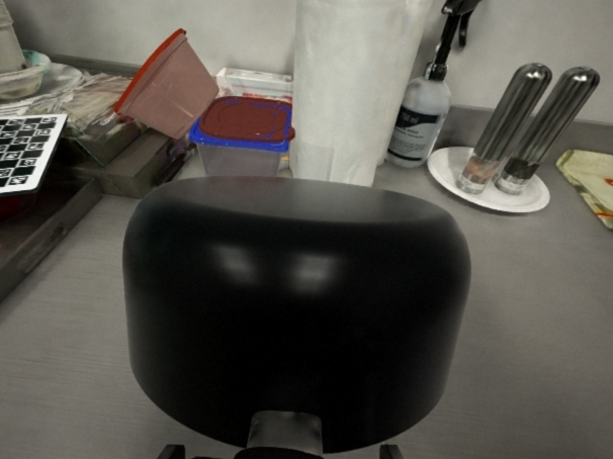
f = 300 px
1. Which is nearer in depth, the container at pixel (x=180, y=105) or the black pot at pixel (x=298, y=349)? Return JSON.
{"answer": "black pot"}
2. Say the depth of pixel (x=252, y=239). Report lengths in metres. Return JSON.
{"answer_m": 0.126}
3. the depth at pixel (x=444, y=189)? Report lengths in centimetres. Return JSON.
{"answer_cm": 59.0}
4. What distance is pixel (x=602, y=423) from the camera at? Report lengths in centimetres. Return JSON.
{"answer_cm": 30.5}
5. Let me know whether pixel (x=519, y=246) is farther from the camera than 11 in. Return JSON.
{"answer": true}
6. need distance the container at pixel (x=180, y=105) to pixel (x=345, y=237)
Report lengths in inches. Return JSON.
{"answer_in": 18.2}
